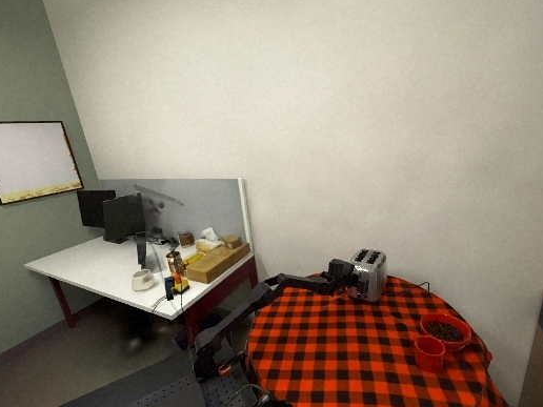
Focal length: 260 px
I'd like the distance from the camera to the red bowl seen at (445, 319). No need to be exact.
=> approximately 1.0 meters
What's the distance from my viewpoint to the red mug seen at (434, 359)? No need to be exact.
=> approximately 0.8 meters
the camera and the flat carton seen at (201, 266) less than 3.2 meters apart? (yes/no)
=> yes
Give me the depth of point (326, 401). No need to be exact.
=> approximately 0.8 meters
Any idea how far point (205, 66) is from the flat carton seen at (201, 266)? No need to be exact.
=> approximately 1.3 meters
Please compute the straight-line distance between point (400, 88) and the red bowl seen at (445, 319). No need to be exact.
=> approximately 1.0 meters
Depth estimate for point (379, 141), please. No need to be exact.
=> approximately 1.4 meters
